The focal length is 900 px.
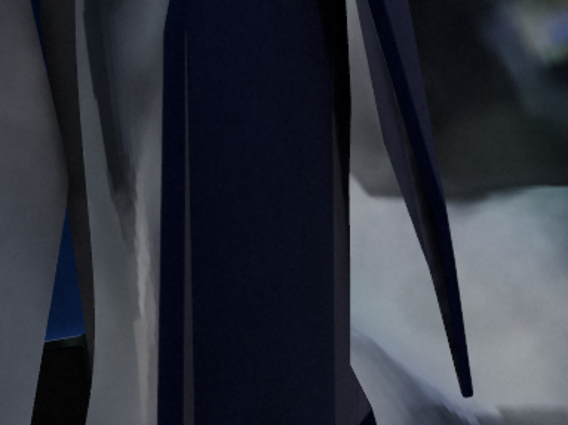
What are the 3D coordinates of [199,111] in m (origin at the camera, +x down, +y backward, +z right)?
(-0.007, -0.063, -0.006)

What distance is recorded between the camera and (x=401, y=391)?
22.5cm

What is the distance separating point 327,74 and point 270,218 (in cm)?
2.5

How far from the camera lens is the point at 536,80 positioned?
5.89 inches

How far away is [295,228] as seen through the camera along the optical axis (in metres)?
0.091

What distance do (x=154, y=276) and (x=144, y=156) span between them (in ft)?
0.131

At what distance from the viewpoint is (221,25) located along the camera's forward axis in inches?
2.59

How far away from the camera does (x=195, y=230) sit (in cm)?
6.4

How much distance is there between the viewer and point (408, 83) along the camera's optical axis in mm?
92

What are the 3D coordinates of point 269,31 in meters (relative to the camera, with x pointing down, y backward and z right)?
(-0.015, -0.077, -0.001)

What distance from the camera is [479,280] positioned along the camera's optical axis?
0.185 meters

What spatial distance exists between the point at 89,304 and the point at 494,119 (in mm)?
241

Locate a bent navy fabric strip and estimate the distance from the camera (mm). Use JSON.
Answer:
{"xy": [269, 339], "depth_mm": 84}

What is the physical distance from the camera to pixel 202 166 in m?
0.064

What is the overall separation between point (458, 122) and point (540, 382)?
62mm
